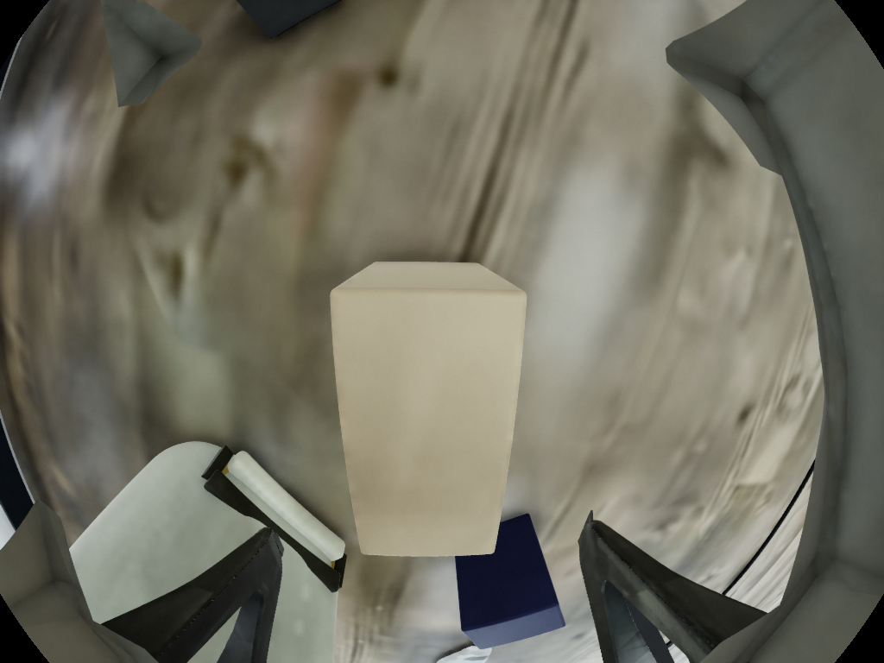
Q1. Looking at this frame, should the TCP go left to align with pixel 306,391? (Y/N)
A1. Y

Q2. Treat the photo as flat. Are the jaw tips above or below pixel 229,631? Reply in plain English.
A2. In the photo, the jaw tips are above pixel 229,631.

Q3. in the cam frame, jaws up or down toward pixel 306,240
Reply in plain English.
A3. Shift up.

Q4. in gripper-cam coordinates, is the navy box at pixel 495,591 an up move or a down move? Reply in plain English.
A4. That's a move down.

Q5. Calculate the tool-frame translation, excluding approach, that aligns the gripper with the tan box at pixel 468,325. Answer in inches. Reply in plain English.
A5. Shift 0.5 inches right and 2.3 inches up.

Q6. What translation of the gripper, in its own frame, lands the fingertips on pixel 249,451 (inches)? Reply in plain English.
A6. You'd move 5.1 inches left, 2.4 inches down and 4.6 inches forward.

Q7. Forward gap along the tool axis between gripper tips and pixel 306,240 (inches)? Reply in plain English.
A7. 4.9 inches.

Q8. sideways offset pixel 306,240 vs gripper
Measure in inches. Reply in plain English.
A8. Best guess: 2.6 inches left.

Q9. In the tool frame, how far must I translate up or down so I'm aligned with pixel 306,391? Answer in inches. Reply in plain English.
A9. Shift 0.4 inches down.

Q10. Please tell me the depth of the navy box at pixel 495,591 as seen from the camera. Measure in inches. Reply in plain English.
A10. About 7.1 inches from the camera.

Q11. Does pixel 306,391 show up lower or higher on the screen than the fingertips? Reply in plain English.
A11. In the image, pixel 306,391 appears higher than the fingertips.

